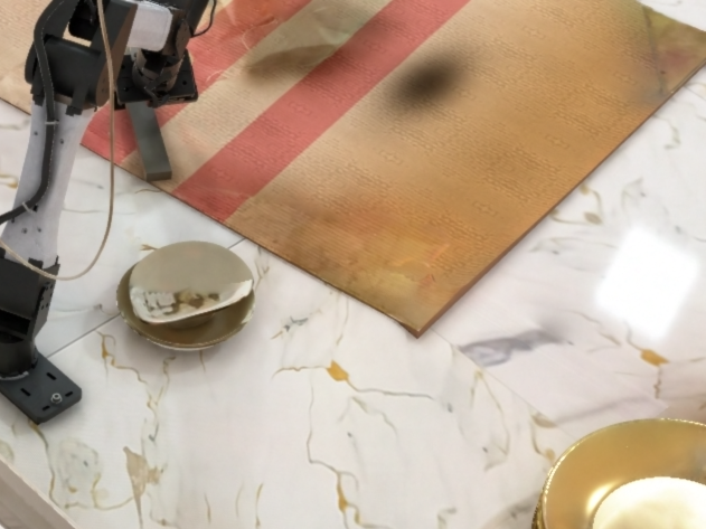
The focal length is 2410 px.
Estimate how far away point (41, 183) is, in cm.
274.1
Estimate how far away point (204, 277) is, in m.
2.944
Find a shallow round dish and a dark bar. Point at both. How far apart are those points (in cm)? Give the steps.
Shallow round dish: pixel (222, 282), depth ≈ 294.0 cm
Dark bar: pixel (147, 154), depth ≈ 313.9 cm
Gap across the image ≈ 19.5 cm
Depth gap = 313.9 - 294.0 = 19.9 cm
Straight-line distance = √(gap across the image² + depth gap²) = √(19.5² + 19.9²) = 27.9 cm
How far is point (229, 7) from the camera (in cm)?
337.9
